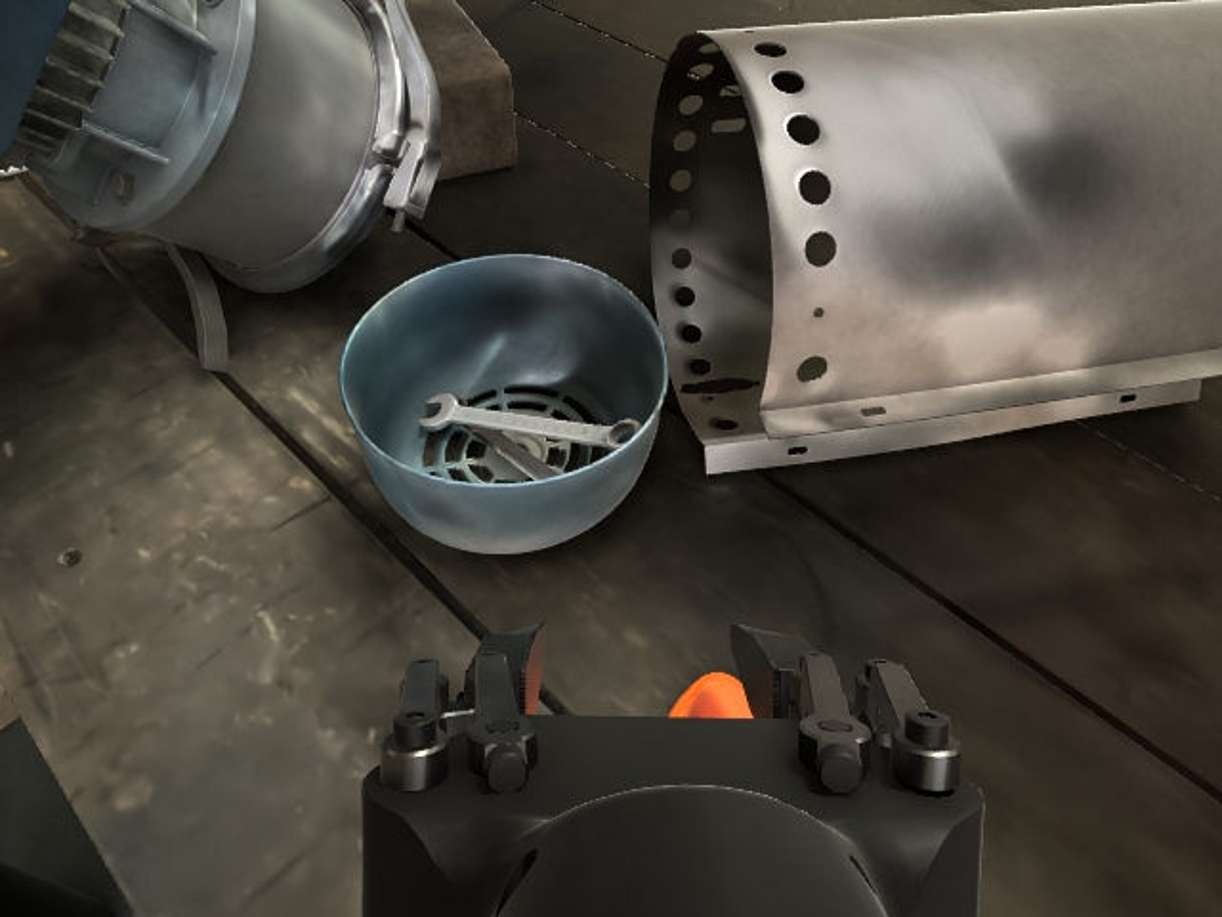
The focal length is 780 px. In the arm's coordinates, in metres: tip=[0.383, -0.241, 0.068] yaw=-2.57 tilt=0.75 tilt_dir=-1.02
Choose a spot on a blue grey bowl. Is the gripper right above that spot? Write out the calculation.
Blue grey bowl: at (514, 323)
Spot straight below the gripper: (626, 735)
Error right in the image ≈ -0.056 m
Error up in the image ≈ 0.203 m
Image right, in the arm's axes = (cos(yaw), sin(yaw)) = (cos(-2.57), sin(-2.57)) = (-0.841, -0.541)
Image up, in the arm's axes = (-sin(yaw), cos(yaw)) = (0.541, -0.841)
Move = error right × image right + error up × image up = -0.056 × (-0.841, -0.541) + 0.203 × (0.541, -0.841) = (0.157, -0.140) m
New position = tip + move = (0.383, -0.241) + (0.157, -0.140) = (0.540, -0.381) m
Distance to move = √(0.157² + (-0.140)²) = 0.210 m
Lined up (within 0.02 m)? 0.210 ≥ 0.02, so no
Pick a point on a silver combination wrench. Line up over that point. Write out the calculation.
Silver combination wrench: at (505, 419)
Spot straight below the gripper: (626, 735)
Error right in the image ≈ -0.056 m
Error up in the image ≈ 0.137 m
Image right, in the arm's axes = (cos(yaw), sin(yaw)) = (cos(-2.57), sin(-2.57)) = (-0.841, -0.541)
Image up, in the arm's axes = (-sin(yaw), cos(yaw)) = (0.541, -0.841)
Move = error right × image right + error up × image up = -0.056 × (-0.841, -0.541) + 0.137 × (0.541, -0.841) = (0.121, -0.085) m
New position = tip + move = (0.383, -0.241) + (0.121, -0.085) = (0.504, -0.326) m
Distance to move = √(0.121² + (-0.085)²) = 0.148 m
Already lined up (within 0.02 m)? 0.148 ≥ 0.02, so no
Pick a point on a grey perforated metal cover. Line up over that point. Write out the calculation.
Grey perforated metal cover: at (900, 182)
Spot straight below the gripper: (626, 735)
Error right in the image ≈ 0.090 m
Error up in the image ≈ 0.137 m
Image right, in the arm's axes = (cos(yaw), sin(yaw)) = (cos(-2.57), sin(-2.57)) = (-0.841, -0.541)
Image up, in the arm's axes = (-sin(yaw), cos(yaw)) = (0.541, -0.841)
Move = error right × image right + error up × image up = 0.090 × (-0.841, -0.541) + 0.137 × (0.541, -0.841) = (-0.002, -0.164) m
New position = tip + move = (0.383, -0.241) + (-0.002, -0.164) = (0.381, -0.405) m
Distance to move = √((-0.002)² + (-0.164)²) = 0.164 m
Already lined up (within 0.02 m)? 0.164 ≥ 0.02, so no
